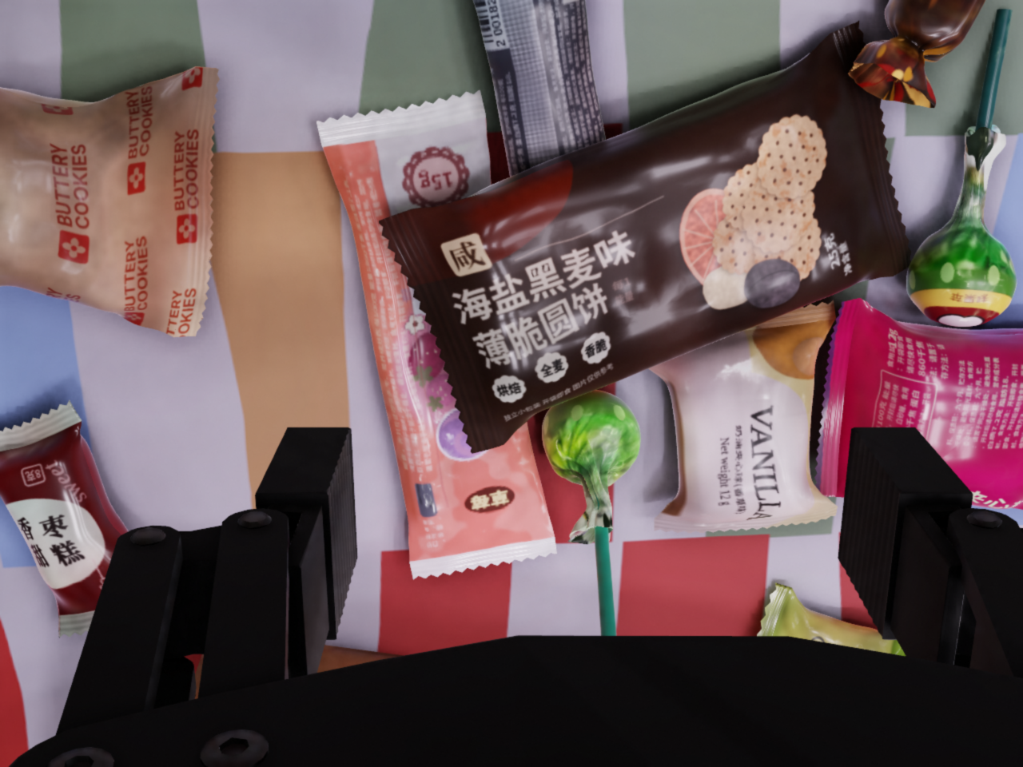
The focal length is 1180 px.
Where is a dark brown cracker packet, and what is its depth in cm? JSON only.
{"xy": [639, 236], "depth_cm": 27.3}
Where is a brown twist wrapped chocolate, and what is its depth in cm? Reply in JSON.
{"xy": [890, 76], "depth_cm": 27.7}
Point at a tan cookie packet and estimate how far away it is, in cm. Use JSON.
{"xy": [77, 165], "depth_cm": 24.8}
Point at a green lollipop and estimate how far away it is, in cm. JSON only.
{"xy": [955, 262], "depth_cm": 28.9}
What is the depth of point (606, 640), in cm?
9.5
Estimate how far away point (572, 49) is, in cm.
27.0
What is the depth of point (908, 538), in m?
0.127
